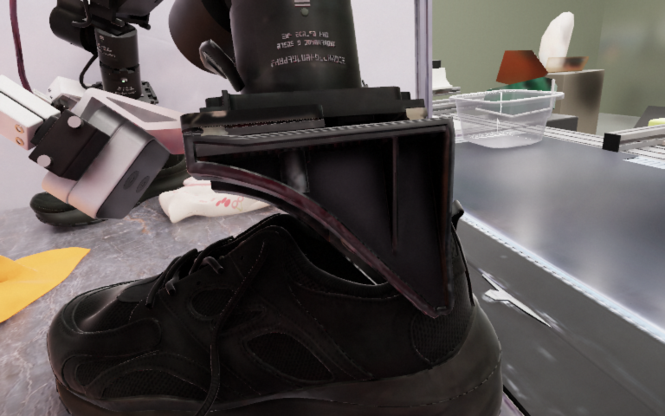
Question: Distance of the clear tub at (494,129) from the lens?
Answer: It's roughly 30.4 inches from the lens.

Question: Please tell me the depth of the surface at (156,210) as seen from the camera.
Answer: Around 24.4 inches.

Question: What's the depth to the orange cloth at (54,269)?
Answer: About 17.5 inches from the camera.

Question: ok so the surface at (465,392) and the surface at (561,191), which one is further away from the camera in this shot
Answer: The farther one is the surface at (561,191).

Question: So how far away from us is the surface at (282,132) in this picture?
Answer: About 5.5 inches from the camera.

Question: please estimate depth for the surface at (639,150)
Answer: Maybe 27.3 inches.

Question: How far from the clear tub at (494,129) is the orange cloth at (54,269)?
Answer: Somewhere around 29.4 inches.

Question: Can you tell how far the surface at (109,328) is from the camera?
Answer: Looks like 9.0 inches.

